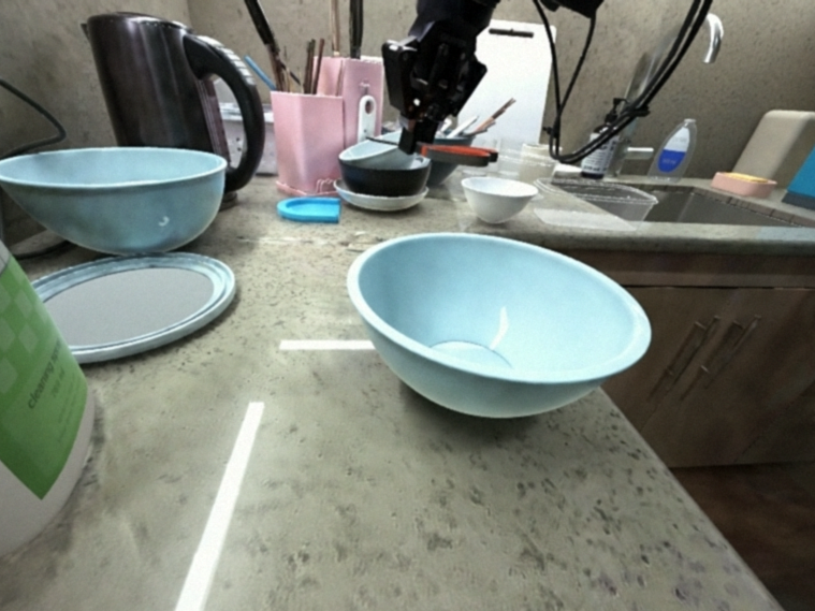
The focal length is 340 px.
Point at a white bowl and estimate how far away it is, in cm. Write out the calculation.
Pixel: (503, 197)
Endpoints: (467, 200), (531, 200)
Span in pixels = 531 - 467 = 64 px
Physical span: about 10.2 cm
Distance = focal length * physical span / span in pixels = 340 * 10.2 / 64 = 54.2 cm
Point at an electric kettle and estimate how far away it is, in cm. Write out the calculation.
Pixel: (139, 59)
Endpoints: (142, 146), (200, 36)
Span in pixels = sqrt((200 - 142)^2 + (146 - 36)^2) = 124 px
Physical span: about 16.5 cm
Distance = focal length * physical span / span in pixels = 340 * 16.5 / 124 = 45.2 cm
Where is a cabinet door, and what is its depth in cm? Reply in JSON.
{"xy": [748, 359], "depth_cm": 83.3}
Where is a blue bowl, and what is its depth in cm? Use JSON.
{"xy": [144, 215], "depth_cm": 34.1}
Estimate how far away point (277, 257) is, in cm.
42.9
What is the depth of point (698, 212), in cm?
105.8
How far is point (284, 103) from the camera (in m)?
0.60
